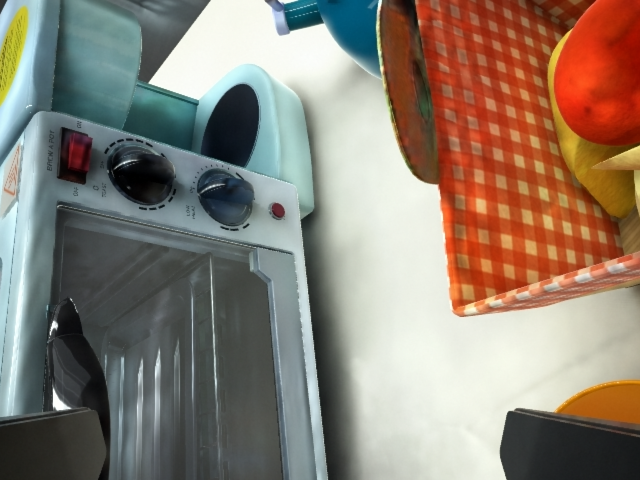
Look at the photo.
As seen in the photo, which lies farther from the camera: the surface at x=627, y=127 or the surface at x=28, y=187?
Answer: the surface at x=28, y=187
distance from camera to the surface at x=488, y=368 (cm)?
Answer: 33.8 cm
How far from the camera would you say the surface at x=101, y=458 is (cm)?
Answer: 12.1 cm
Between the surface at x=627, y=127 and the surface at x=488, y=368, how far is it (cm)?
Answer: 14.9 cm
Which is further off, the surface at x=557, y=468 or the surface at x=588, y=306?
Answer: the surface at x=588, y=306
Give the 3D distance separating the surface at x=433, y=239 and the surface at x=557, y=468. (in cm)
Answer: 29.4 cm
Is the separation between the surface at x=433, y=239 and the camera under 20 cm? Yes or no?
Answer: no
